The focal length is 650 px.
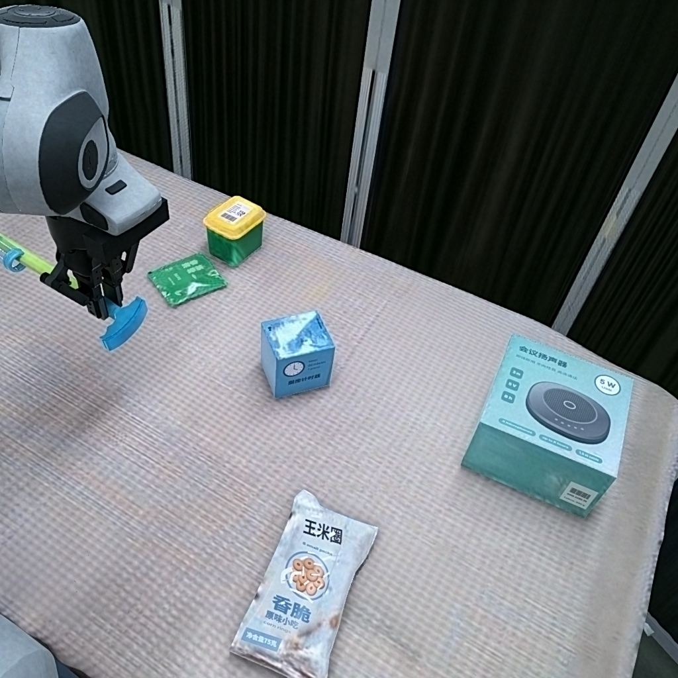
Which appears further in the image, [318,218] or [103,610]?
[318,218]

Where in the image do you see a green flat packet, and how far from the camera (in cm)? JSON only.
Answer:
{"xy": [186, 273], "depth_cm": 101.0}

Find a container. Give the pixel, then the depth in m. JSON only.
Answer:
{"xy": [242, 234], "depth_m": 0.998}

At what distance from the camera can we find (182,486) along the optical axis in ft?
2.545

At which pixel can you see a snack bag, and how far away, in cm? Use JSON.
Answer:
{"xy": [301, 603], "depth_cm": 66.2}

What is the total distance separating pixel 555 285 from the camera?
1678 millimetres

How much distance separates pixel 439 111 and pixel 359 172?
0.215 meters

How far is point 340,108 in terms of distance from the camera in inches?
53.83

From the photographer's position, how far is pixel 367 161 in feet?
4.583

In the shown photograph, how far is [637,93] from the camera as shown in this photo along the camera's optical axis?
4.237 feet

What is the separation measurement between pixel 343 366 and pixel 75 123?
1.684ft

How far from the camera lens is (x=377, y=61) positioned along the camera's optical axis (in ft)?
4.073

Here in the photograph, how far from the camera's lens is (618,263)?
1504 millimetres

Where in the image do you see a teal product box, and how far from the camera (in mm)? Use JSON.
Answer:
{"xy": [546, 432], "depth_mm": 758}

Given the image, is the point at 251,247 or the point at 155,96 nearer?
the point at 251,247

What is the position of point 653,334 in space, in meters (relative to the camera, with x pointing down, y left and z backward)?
(-0.010, -0.629, -1.297)

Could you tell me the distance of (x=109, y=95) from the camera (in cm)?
163.5

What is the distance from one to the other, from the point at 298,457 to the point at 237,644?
240 millimetres

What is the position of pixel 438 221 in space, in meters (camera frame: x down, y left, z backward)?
(-0.275, -0.234, -1.521)

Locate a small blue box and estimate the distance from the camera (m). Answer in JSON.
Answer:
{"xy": [302, 341], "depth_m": 0.836}

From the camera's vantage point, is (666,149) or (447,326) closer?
(447,326)

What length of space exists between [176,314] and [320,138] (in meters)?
0.669
